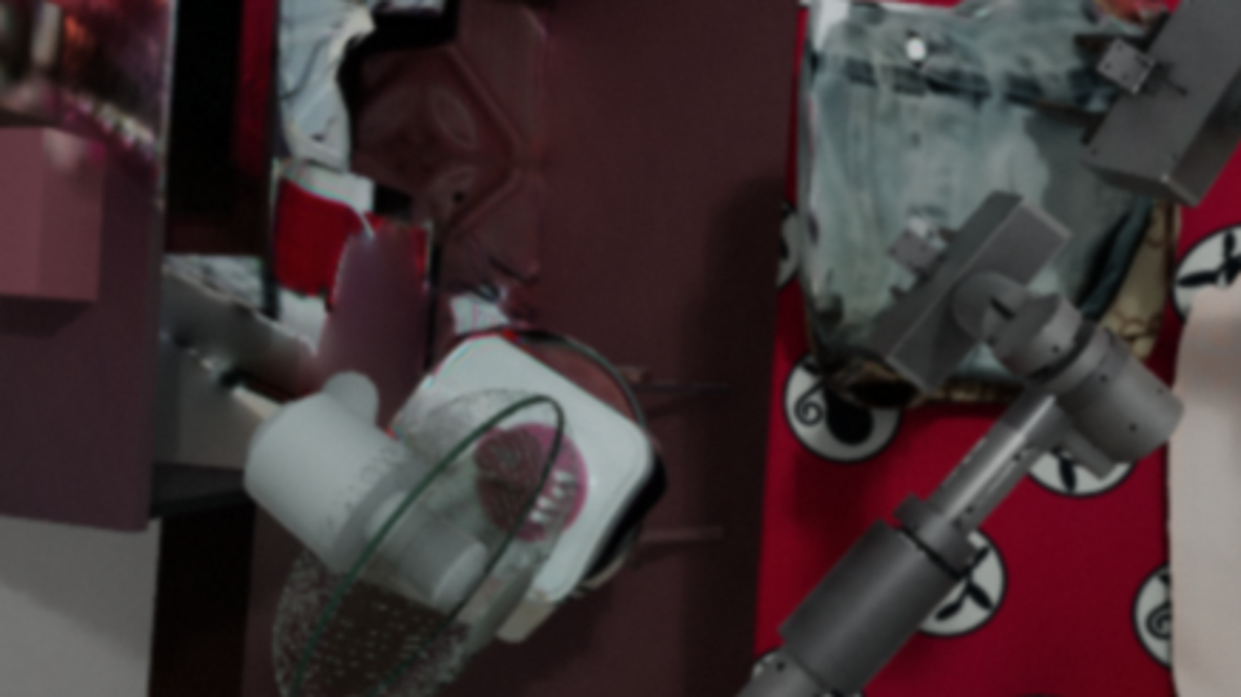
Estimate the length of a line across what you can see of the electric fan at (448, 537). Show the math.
Actual size ≈ 37.9 cm
Endpoints: (340, 373), (517, 642)
Apparent size = sqrt((517 - 340)^2 + (642 - 373)^2) = 322 px
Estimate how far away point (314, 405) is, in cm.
94.6
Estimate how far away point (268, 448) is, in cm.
92.3
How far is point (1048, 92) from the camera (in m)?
0.921
